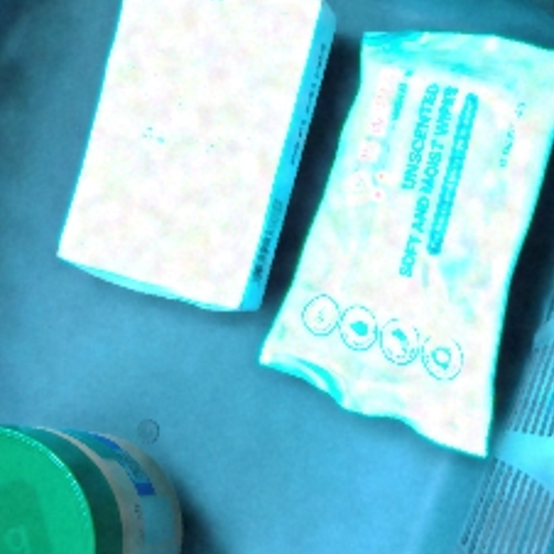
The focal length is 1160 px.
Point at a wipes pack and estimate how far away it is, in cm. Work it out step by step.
Position in the image: (373, 295)
Endpoints: (370, 413), (473, 34)
Size in the image = sqrt((473 - 370)^2 + (413 - 34)^2) = 393 px
True size ≈ 12.6 cm
Depth = focal length * true size / size in the image = 1160 * 12.6 / 393 = 37.2 cm
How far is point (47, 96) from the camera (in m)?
0.42
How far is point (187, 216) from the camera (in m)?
0.38
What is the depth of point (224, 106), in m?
0.38
